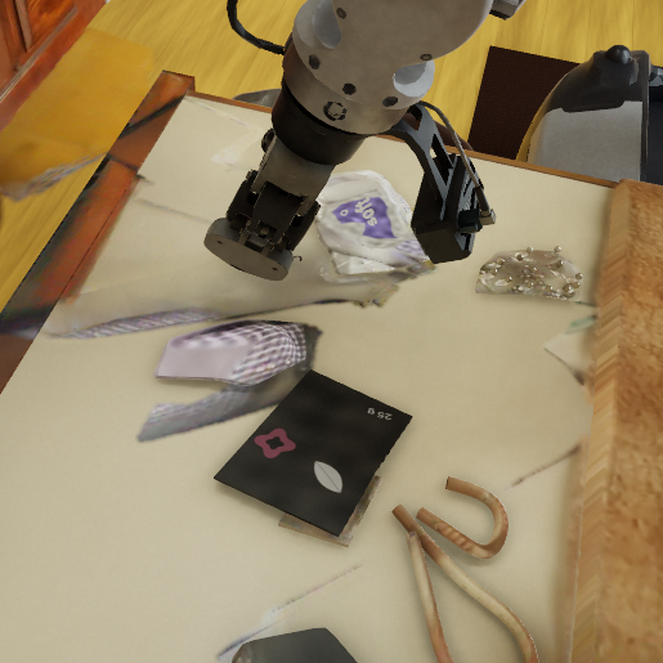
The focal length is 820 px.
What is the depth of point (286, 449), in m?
0.497
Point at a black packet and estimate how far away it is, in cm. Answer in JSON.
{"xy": [310, 447], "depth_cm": 49.8}
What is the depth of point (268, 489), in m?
0.478
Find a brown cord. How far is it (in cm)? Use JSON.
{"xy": [528, 649], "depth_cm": 42.4}
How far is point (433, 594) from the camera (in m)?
0.442
